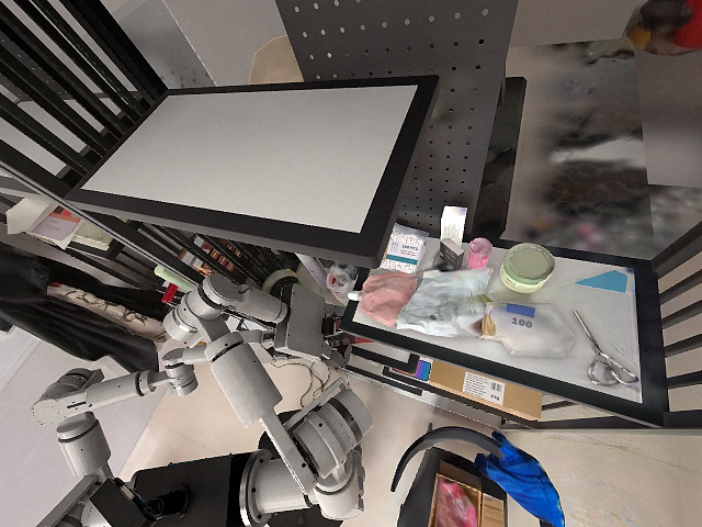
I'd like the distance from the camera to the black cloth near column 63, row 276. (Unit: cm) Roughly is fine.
In camera coordinates, the black cloth near column 63, row 276 has a depth of 117 cm.

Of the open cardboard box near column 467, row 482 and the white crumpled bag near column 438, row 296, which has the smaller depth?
Looking at the open cardboard box near column 467, row 482 and the white crumpled bag near column 438, row 296, what sits nearer the lens is the white crumpled bag.

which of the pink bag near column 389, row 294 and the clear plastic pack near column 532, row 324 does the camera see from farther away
Depth comparison of the pink bag near column 389, row 294 and the clear plastic pack near column 532, row 324: the farther is the pink bag.

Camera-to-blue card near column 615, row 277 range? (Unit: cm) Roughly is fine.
The range from the camera to the blue card near column 615, row 277 is 54 cm.

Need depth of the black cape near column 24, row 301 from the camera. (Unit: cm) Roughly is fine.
From where the picture was taken, the black cape near column 24, row 301 is about 108 cm away.

